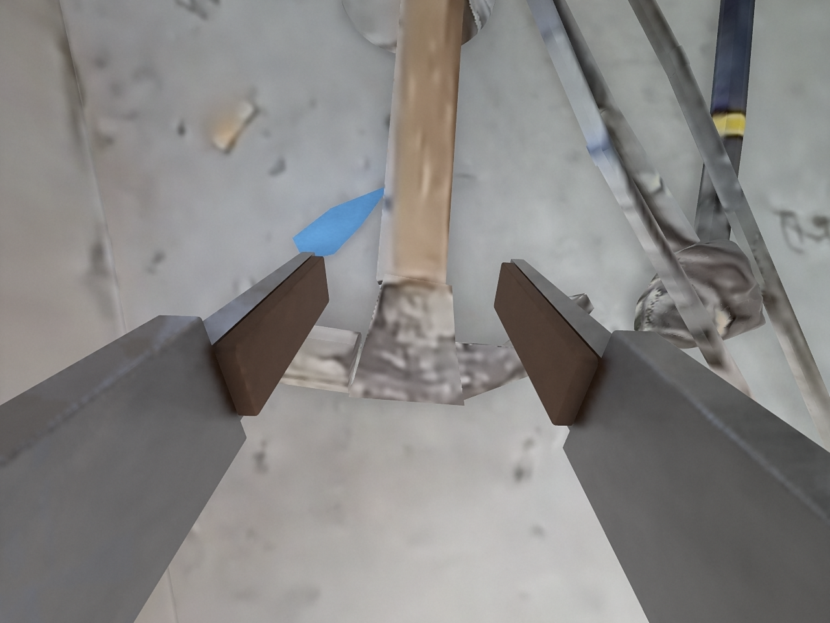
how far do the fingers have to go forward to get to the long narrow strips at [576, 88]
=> 4.8 centimeters
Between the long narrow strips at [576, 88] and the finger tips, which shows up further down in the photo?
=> the finger tips
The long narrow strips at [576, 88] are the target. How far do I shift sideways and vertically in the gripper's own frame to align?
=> right 5.8 centimeters; up 5.5 centimeters
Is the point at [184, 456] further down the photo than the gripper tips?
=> yes
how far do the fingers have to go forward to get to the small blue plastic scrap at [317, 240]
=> 4.8 centimeters
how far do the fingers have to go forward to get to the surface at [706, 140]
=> 5.5 centimeters
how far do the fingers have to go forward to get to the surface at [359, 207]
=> 5.6 centimeters
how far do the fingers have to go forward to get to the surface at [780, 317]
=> 2.0 centimeters
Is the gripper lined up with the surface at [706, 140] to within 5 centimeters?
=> no
